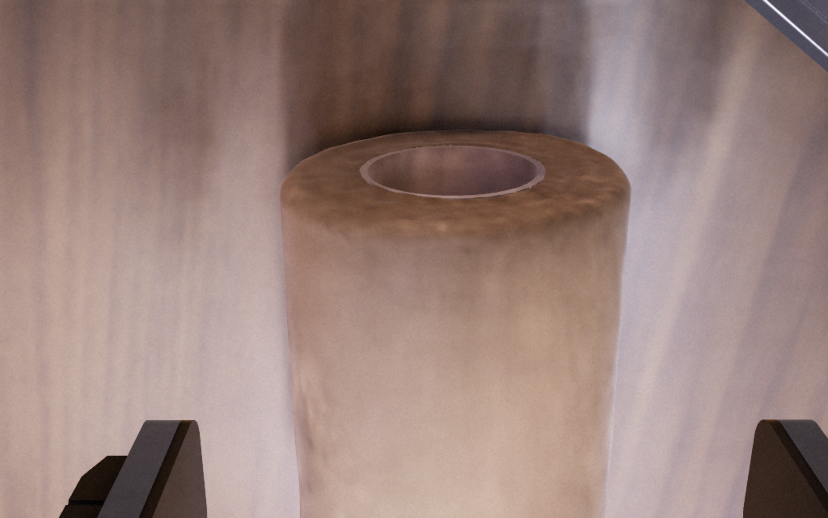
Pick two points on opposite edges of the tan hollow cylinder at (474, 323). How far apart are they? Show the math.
Real size ≈ 5.4 cm
Edges: (287, 323), (620, 323)
Size in the image = 620 - 287 = 333 px
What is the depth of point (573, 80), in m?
0.188
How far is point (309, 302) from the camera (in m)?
0.152
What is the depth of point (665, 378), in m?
0.212
